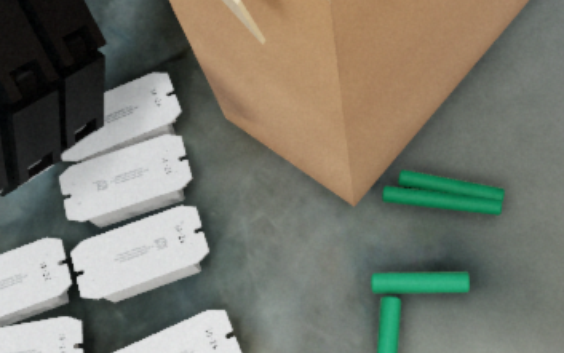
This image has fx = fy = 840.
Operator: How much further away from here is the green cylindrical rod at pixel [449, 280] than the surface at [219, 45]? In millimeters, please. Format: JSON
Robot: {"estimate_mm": 71}
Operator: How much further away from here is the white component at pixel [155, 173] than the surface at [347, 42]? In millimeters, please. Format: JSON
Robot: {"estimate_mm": 216}
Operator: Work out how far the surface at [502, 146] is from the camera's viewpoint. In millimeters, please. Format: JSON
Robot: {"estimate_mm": 538}
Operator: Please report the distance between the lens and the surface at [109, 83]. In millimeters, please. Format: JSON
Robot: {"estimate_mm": 601}
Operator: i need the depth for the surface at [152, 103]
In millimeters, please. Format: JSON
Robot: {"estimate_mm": 564}
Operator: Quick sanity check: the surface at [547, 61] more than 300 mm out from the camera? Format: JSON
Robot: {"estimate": true}
